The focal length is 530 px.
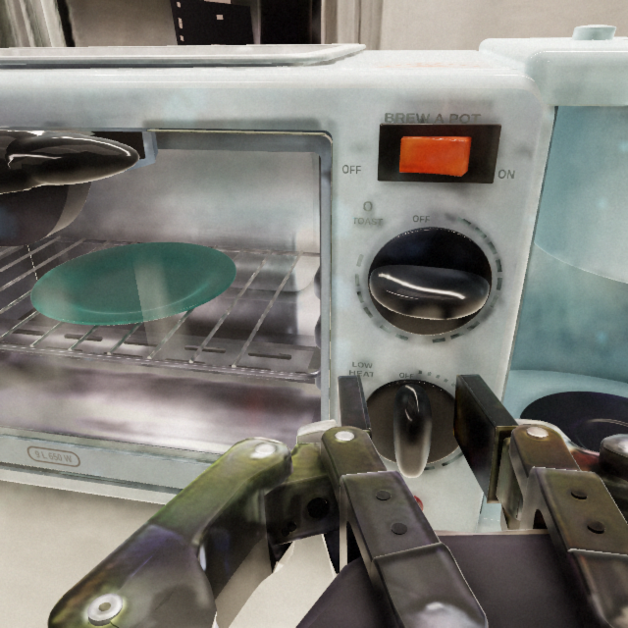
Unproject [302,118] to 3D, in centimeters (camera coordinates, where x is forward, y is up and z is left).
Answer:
(14.8, 5.4, 0.3)

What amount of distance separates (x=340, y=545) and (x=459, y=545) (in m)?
0.025

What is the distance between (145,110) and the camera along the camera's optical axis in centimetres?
15.6

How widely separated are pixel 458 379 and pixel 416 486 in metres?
0.059

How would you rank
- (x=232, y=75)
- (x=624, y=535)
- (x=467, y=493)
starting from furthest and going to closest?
1. (x=467, y=493)
2. (x=232, y=75)
3. (x=624, y=535)

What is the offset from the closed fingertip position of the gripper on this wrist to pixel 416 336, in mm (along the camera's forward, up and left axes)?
(2, 22, -4)

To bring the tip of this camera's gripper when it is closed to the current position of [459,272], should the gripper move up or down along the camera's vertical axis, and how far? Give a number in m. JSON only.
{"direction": "up", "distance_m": 0.041}

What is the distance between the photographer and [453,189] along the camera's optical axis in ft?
0.491

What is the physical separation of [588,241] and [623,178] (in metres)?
0.023

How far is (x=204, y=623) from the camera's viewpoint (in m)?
0.075

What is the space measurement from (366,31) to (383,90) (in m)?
1.259

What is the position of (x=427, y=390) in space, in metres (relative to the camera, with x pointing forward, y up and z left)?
(0.179, -0.025, -0.038)

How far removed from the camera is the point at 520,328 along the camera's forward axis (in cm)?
29.4

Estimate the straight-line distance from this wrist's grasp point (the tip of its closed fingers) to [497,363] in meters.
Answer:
0.032

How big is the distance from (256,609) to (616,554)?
0.181 m

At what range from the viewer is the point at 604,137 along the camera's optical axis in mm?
162

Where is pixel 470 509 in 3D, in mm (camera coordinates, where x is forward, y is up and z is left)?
(202, -74, -59)

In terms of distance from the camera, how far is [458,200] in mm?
151

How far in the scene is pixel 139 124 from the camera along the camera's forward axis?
0.158m

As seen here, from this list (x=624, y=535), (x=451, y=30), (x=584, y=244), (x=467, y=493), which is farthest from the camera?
(x=451, y=30)

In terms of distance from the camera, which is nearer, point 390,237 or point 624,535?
point 624,535

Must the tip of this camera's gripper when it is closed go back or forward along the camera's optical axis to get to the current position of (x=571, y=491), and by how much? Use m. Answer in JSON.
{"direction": "back", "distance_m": 0.075}

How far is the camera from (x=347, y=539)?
99 mm

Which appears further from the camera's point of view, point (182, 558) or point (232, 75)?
point (232, 75)

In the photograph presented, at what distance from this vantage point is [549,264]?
0.278 metres

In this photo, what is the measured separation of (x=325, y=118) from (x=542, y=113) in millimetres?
56

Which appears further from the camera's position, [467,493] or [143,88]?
[467,493]
